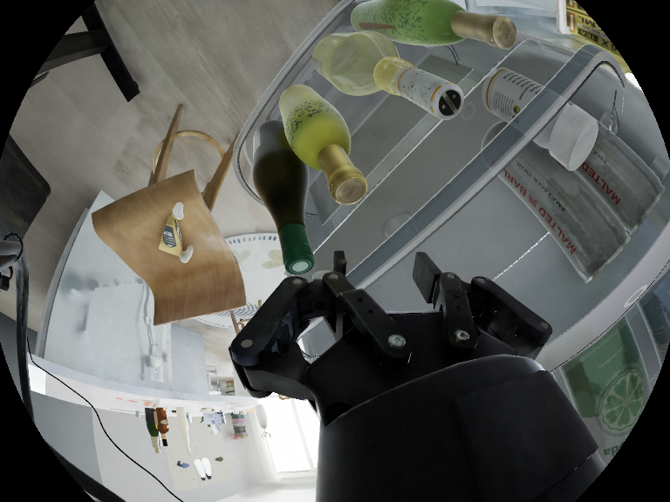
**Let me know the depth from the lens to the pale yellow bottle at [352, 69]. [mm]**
190

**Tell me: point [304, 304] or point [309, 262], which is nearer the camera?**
point [304, 304]

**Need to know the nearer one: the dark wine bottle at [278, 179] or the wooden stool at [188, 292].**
dark wine bottle

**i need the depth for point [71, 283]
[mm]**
510

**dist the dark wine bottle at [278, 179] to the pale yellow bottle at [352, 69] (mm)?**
143

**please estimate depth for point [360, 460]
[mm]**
32

